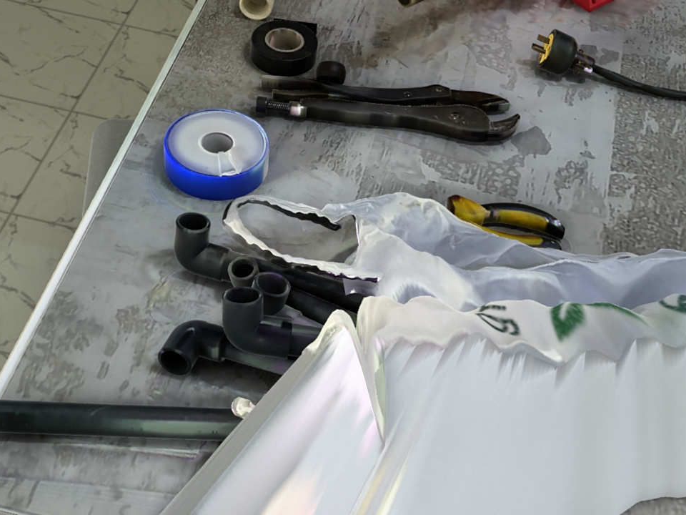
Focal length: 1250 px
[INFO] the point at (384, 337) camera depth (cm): 75.4
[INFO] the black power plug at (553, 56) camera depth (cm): 114.3
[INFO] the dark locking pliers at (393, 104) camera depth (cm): 110.1
